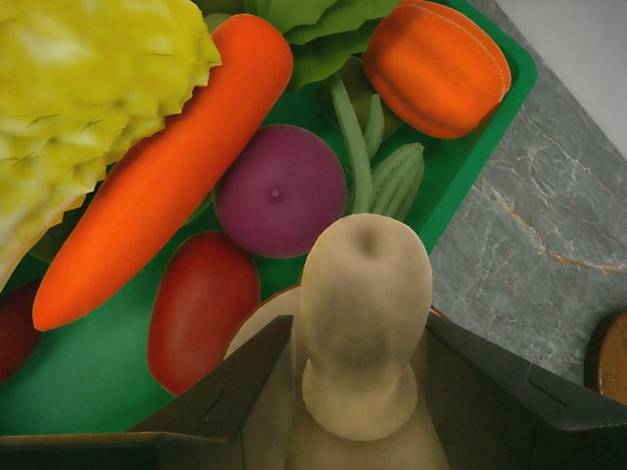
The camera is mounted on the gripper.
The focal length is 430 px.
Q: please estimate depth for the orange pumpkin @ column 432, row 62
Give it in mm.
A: Approx. 211 millimetres
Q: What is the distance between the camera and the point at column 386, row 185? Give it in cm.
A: Approx. 21.3 centimetres
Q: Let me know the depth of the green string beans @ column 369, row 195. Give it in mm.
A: Approx. 201 millimetres
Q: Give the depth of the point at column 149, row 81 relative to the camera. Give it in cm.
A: Approx. 14.3 centimetres
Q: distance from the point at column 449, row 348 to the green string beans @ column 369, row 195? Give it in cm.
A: Approx. 12.5 centimetres
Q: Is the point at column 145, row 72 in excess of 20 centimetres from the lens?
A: No
